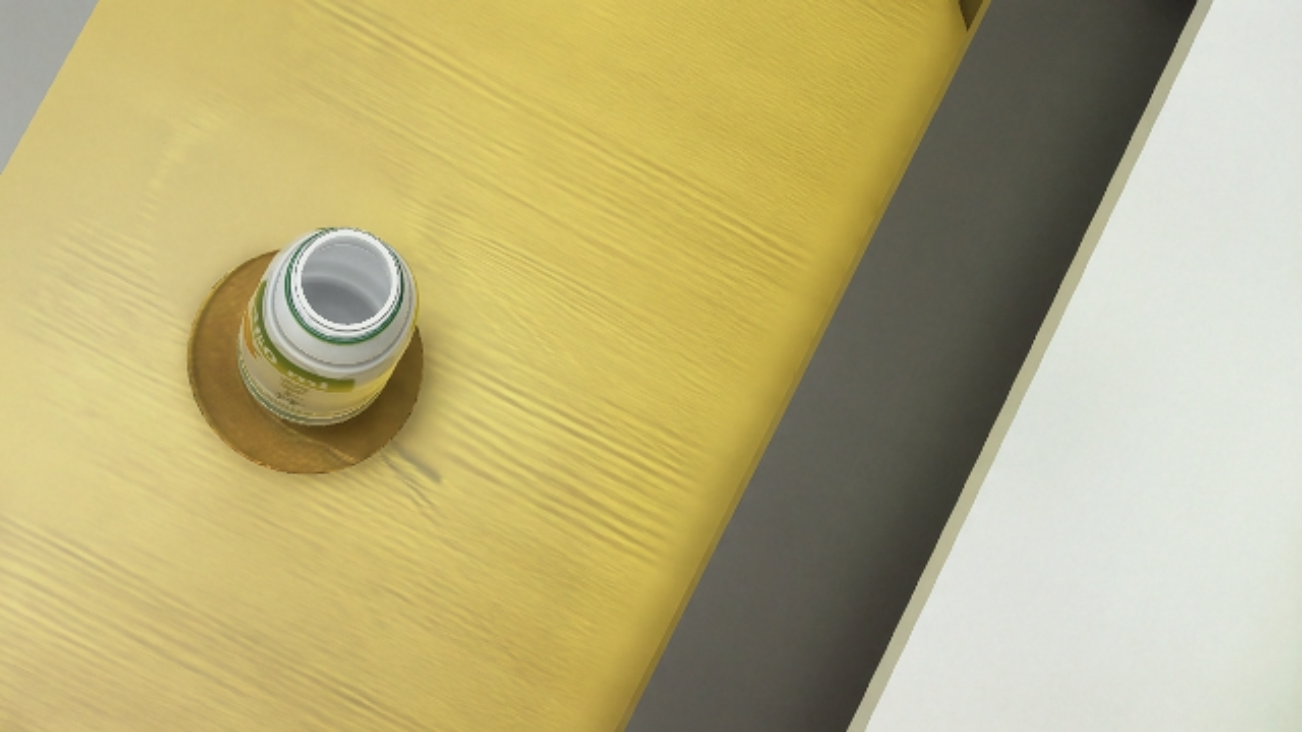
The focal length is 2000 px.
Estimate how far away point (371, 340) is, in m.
0.688
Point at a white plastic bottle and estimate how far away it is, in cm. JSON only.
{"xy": [346, 303], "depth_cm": 85.5}
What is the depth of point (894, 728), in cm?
55.6
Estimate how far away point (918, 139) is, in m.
0.798
